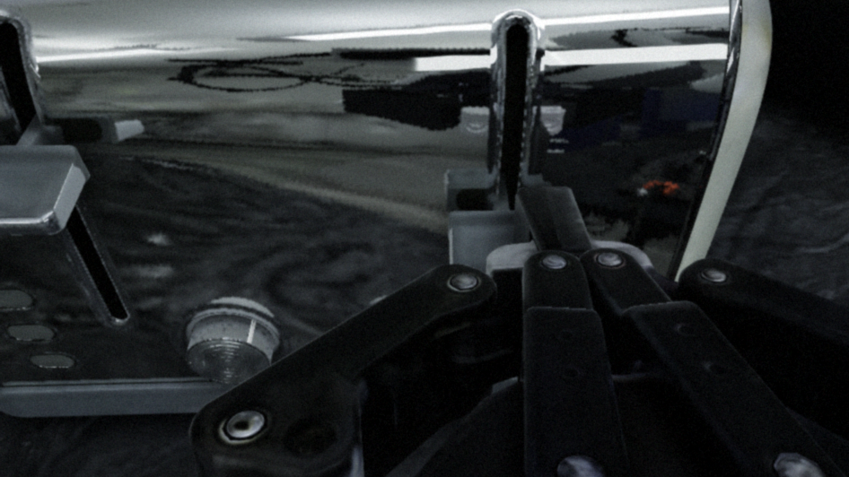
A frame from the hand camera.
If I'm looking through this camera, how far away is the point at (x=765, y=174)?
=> 376 millimeters
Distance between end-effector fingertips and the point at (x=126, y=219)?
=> 117 millimeters
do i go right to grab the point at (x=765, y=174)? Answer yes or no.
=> Yes
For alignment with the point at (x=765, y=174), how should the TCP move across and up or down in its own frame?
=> Right: 164 millimeters, down: 66 millimeters
